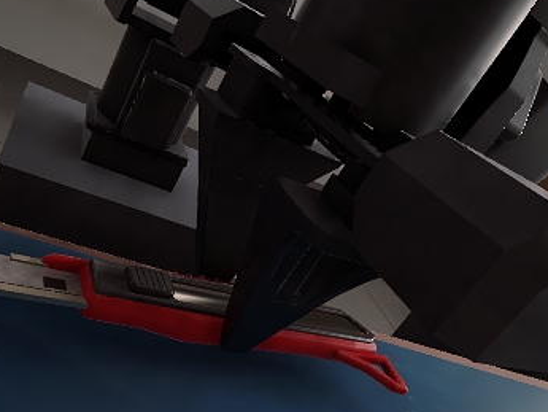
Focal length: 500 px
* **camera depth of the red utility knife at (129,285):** 15.7 centimeters
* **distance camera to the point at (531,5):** 14.1 centimeters
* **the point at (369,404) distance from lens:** 22.5 centimeters
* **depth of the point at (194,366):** 18.5 centimeters
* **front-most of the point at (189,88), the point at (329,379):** the point at (329,379)
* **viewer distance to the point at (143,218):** 27.6 centimeters
